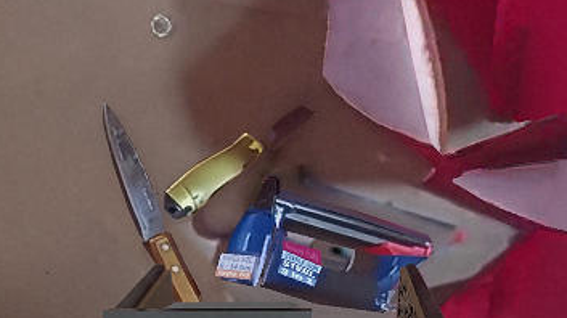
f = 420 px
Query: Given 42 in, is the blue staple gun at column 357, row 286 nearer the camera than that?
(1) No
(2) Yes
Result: 2
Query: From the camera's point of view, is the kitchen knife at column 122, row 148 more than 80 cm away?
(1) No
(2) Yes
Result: 1
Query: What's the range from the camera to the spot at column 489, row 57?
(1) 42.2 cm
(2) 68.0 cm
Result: 1
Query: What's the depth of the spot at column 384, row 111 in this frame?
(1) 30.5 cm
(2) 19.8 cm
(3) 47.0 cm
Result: 3
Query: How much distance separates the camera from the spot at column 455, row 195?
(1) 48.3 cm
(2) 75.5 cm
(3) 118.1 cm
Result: 1
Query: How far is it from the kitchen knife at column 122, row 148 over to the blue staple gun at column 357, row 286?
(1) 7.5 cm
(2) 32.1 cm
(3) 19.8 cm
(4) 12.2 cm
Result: 2
